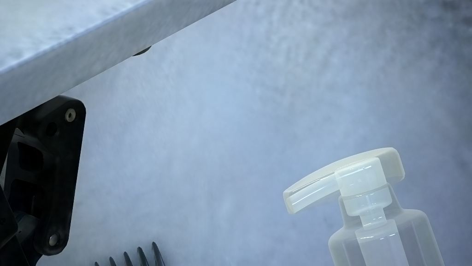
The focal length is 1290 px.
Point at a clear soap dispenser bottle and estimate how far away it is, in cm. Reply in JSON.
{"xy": [327, 188], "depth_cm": 39.2}
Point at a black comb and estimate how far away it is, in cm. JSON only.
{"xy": [160, 261], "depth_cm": 66.3}
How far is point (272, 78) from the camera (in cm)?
70.2
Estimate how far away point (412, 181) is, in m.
0.730
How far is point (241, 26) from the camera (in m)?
0.697
